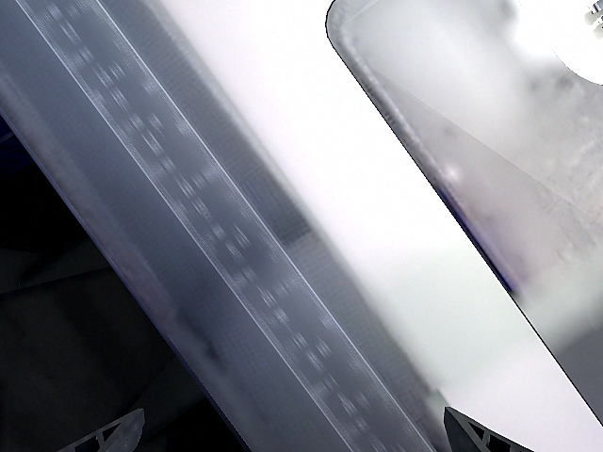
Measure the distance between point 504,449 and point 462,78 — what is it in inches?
5.59

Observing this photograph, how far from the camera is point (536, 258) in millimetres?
229

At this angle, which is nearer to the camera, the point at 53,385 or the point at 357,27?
the point at 357,27

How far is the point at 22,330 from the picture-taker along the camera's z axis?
38.0cm

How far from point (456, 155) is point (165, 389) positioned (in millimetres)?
664

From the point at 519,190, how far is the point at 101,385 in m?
0.325

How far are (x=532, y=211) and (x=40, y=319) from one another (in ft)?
1.077

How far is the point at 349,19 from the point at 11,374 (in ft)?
0.878

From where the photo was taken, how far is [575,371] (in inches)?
9.05

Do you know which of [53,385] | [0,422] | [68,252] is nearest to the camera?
[0,422]

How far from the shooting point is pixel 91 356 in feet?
1.451

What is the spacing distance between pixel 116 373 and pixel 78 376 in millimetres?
57

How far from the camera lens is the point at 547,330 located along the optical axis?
0.230m

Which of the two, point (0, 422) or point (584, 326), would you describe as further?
point (0, 422)

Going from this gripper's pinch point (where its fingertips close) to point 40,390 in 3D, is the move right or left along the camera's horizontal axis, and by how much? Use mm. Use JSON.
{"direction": "left", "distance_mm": 152}

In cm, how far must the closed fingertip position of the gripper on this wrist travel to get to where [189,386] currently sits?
67.9

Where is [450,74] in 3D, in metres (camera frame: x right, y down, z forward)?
(0.057, -0.057, 0.228)

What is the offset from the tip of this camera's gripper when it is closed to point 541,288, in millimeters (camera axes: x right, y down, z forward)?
(93, -25, 73)

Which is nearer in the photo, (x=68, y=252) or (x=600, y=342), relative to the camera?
(x=600, y=342)

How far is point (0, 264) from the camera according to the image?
0.821m

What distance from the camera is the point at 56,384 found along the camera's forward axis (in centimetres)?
37.4

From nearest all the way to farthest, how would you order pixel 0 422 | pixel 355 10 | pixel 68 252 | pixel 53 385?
pixel 355 10
pixel 0 422
pixel 53 385
pixel 68 252

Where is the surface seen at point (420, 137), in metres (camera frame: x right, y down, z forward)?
(0.045, -0.034, 0.229)

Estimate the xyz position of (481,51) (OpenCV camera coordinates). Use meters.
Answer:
(0.068, -0.066, 0.228)

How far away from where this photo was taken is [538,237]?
22.9 cm

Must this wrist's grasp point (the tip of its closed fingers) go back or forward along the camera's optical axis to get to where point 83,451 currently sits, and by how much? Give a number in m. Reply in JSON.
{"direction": "back", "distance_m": 0.021}

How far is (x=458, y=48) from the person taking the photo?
0.749ft
